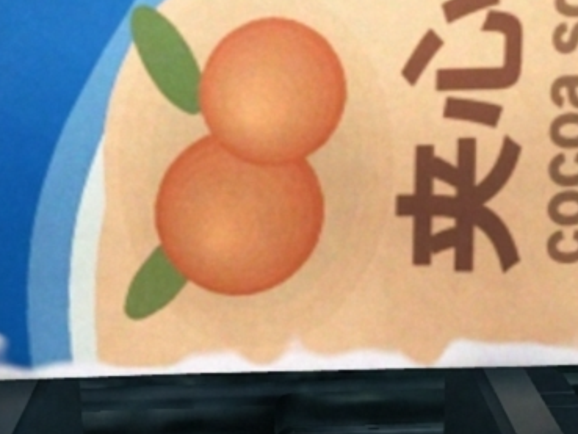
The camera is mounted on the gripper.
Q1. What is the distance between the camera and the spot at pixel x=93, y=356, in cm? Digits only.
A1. 13.8

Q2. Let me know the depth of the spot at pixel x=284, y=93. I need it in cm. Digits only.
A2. 13.2

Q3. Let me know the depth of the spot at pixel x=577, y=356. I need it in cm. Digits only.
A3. 13.9

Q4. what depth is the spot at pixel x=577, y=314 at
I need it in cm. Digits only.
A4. 13.8

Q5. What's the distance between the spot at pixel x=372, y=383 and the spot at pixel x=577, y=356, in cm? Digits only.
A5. 7.5

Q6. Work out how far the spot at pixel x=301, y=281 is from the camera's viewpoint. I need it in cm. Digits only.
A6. 13.7

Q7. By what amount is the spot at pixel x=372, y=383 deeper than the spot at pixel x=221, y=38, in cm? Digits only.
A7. 7.9

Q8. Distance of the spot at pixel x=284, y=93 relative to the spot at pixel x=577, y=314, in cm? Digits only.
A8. 4.4

